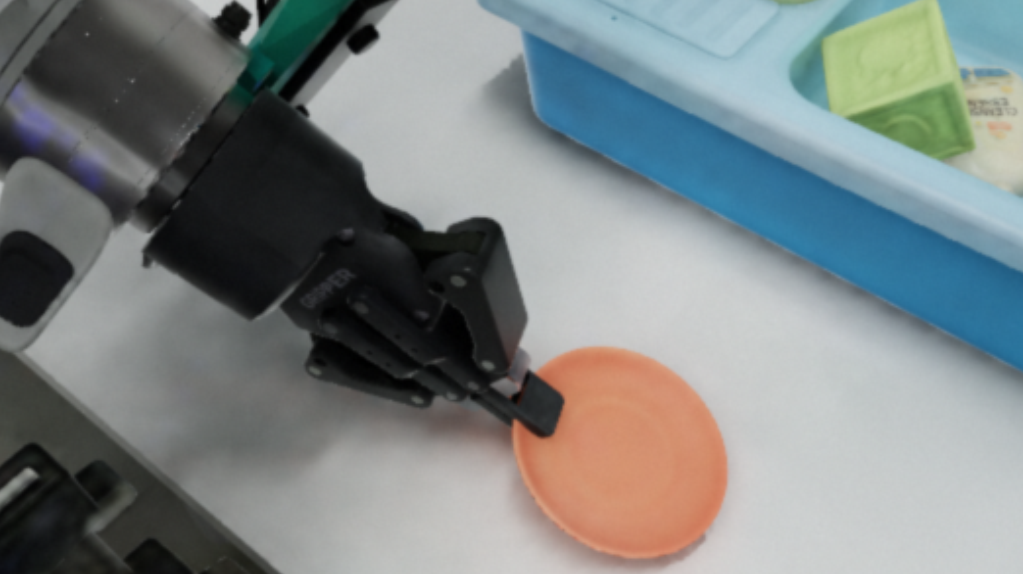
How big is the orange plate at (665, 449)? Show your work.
Real size ≈ 7.8 cm
Opposite edges: (557, 423), (722, 499)
Apparent size = sqrt((722 - 557)^2 + (499 - 423)^2) = 182 px
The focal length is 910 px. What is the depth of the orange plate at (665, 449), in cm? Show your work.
Distance from the camera = focal length * real size / apparent size = 910 * 7.8 / 182 = 39.0 cm
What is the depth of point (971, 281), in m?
0.41
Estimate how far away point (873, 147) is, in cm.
38.9
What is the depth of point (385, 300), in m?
0.34
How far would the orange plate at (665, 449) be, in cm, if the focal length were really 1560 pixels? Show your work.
Distance from the camera = focal length * real size / apparent size = 1560 * 7.8 / 182 = 66.9 cm
